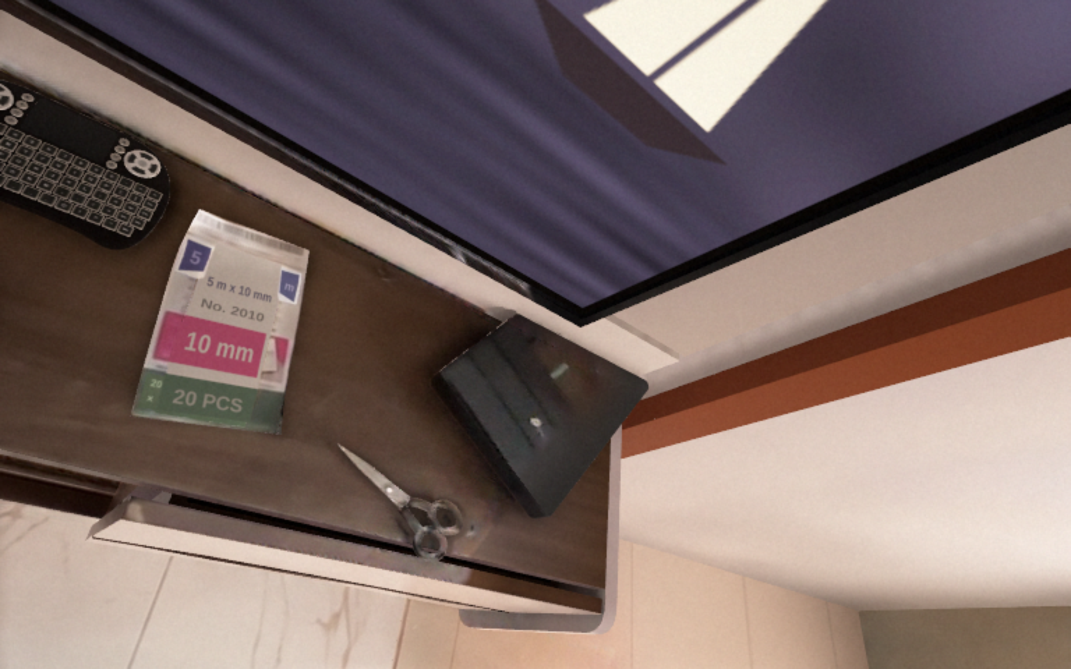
(1) In the real world, how long is the flat printed rectangle?
Solution: roughly 0.17 m
